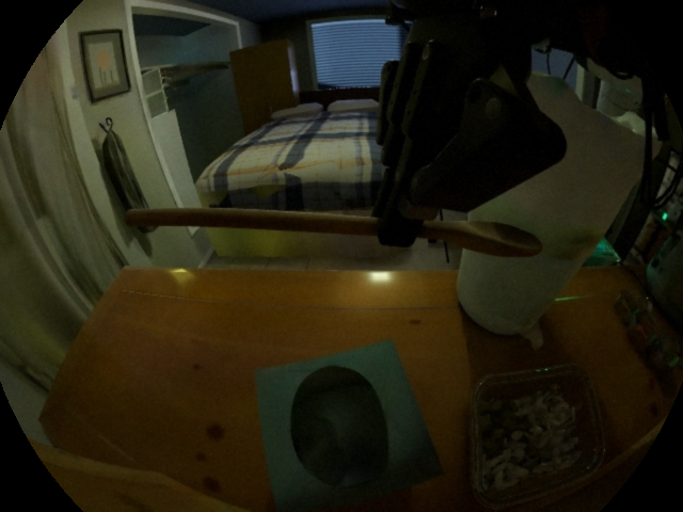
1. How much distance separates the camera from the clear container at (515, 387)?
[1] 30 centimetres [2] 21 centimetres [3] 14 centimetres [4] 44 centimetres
2
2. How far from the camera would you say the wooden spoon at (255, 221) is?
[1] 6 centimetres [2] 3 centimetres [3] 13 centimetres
3
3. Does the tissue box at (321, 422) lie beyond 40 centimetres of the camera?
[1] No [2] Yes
1
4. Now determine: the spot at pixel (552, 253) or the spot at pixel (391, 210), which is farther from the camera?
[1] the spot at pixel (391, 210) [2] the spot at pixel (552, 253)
2
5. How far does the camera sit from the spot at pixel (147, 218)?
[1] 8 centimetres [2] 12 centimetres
2
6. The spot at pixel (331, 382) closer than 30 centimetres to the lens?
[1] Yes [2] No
1
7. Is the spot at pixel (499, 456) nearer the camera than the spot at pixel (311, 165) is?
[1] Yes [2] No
1
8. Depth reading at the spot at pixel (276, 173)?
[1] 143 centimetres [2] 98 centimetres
1
